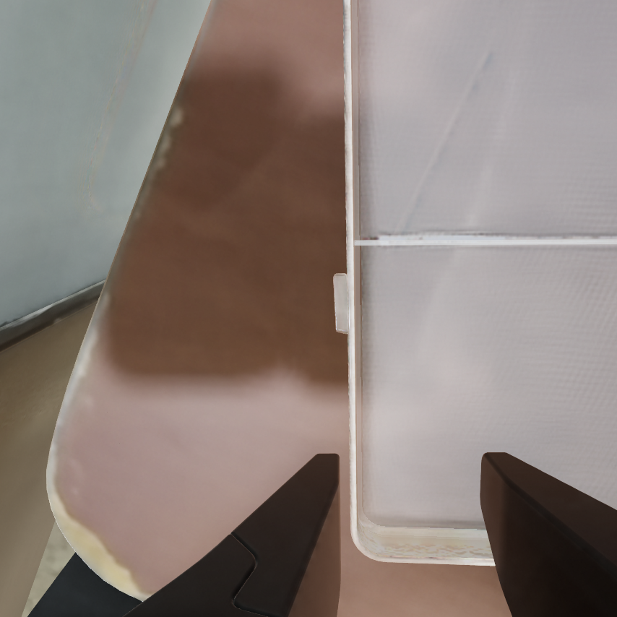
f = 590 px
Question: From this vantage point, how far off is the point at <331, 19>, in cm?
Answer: 11.8cm

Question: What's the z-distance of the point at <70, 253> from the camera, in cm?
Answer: 58.4cm

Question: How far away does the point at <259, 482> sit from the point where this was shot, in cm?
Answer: 14.5cm

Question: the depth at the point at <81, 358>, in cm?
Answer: 14.1cm

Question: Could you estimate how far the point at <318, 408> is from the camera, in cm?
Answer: 13.9cm

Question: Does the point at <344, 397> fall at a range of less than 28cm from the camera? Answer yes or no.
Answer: yes

